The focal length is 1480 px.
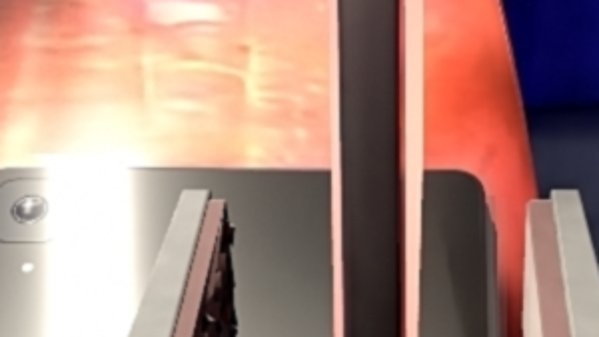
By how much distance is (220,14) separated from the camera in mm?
604

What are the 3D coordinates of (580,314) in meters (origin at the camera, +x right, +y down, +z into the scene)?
(0.030, 0.016, 0.159)

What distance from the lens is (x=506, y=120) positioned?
556 millimetres

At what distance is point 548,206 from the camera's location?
18.0cm

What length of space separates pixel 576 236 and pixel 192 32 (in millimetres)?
437

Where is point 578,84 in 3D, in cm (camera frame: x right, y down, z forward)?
(29.4, -8.9, 154.9)

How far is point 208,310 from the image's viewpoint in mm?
170

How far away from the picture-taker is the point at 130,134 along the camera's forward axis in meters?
0.565

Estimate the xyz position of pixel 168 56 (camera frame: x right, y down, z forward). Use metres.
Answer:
(-0.051, -0.044, 0.590)

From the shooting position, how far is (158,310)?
16.4 centimetres

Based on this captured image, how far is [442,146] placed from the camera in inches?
21.64

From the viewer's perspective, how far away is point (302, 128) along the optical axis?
0.561m

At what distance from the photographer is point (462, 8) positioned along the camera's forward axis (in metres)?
0.597

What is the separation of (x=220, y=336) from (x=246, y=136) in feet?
1.254
